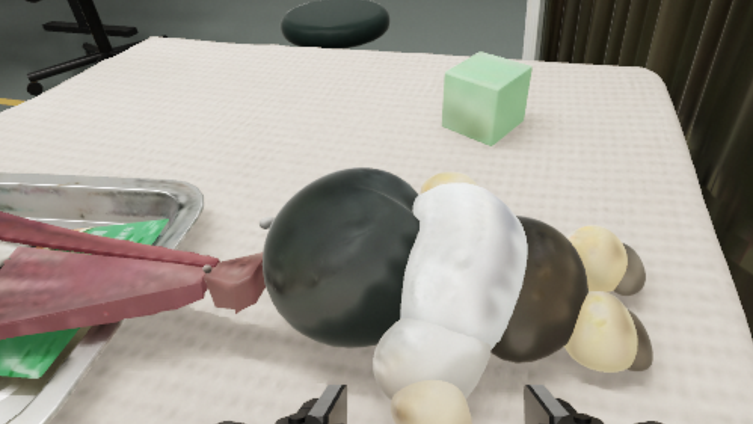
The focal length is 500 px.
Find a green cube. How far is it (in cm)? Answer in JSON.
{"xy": [473, 94], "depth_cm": 38.2}
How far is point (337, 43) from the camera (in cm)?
125.7
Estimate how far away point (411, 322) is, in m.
0.204
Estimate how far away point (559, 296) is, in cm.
22.0
